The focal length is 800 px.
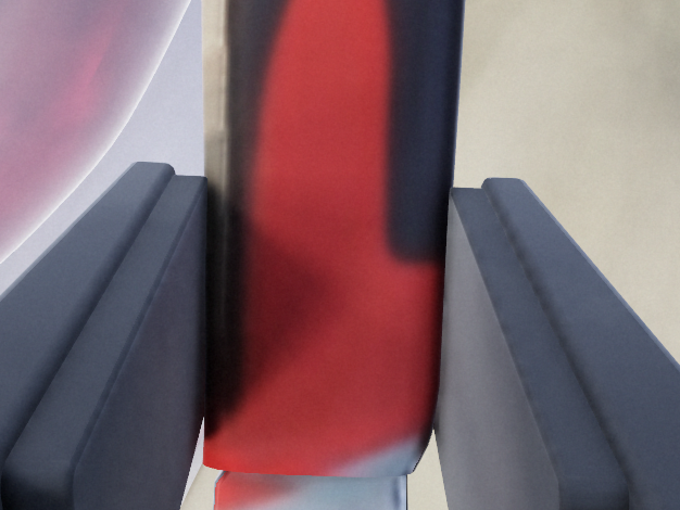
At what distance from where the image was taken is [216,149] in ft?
0.231

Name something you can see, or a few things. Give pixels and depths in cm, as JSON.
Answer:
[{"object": "adjustable wrench", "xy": [332, 336], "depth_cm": 6.9}]

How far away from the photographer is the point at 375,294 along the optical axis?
69 mm

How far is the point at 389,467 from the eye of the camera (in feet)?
0.231

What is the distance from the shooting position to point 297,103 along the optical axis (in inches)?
2.72

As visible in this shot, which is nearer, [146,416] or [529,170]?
[146,416]

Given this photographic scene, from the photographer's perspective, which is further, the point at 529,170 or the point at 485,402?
the point at 529,170

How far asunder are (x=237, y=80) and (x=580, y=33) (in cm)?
10.8

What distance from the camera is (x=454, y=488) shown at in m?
0.063

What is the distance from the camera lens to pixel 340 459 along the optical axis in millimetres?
70

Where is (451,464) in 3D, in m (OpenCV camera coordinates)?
(0.009, 0.017, 0.065)

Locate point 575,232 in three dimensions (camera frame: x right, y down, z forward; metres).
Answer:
(0.046, -0.004, 0.156)

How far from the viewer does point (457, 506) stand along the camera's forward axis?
6.1cm

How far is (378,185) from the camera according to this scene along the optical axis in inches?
2.73

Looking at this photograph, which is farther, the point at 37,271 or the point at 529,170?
the point at 529,170

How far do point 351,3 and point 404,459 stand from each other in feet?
0.131
